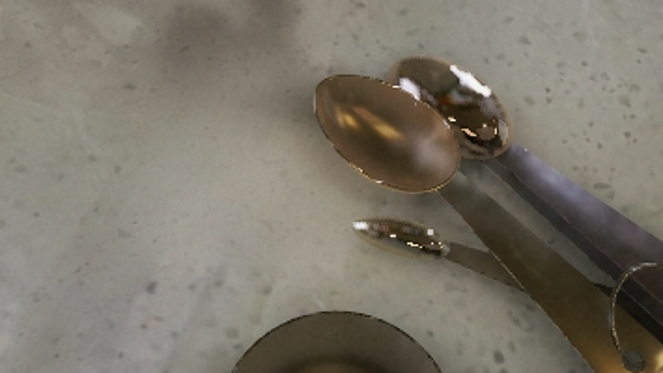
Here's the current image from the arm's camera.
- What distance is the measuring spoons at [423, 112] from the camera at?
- Depth: 24.4cm.
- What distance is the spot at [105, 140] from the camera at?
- Depth: 25.3cm.
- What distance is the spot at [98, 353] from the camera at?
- Depth: 21.4cm.
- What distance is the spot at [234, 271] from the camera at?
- Depth: 22.8cm.
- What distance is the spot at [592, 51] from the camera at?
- Depth: 27.6cm.
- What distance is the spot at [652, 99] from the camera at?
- Depth: 26.5cm.
